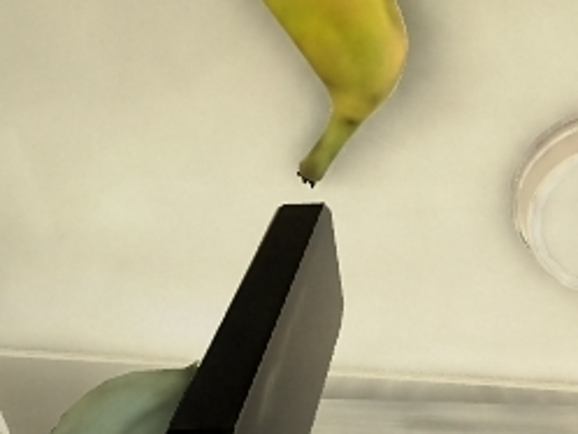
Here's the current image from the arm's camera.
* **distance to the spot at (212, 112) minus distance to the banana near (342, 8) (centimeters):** 8
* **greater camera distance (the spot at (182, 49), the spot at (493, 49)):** spot at (182, 49)
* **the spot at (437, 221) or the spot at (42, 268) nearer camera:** spot at (437, 221)
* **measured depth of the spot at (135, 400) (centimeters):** 8
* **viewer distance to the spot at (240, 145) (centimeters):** 29
